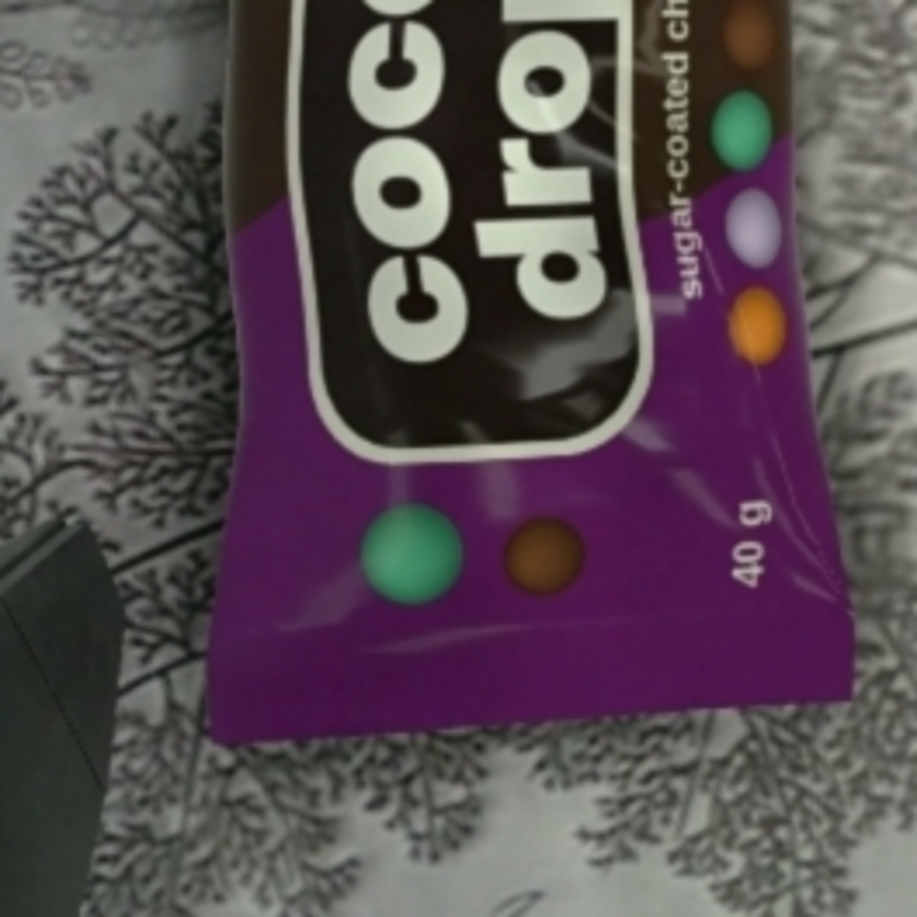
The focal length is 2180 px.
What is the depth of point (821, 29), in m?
0.223
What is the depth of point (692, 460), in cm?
20.9
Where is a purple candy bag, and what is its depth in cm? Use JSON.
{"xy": [613, 262], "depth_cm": 20.3}
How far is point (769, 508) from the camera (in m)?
0.213
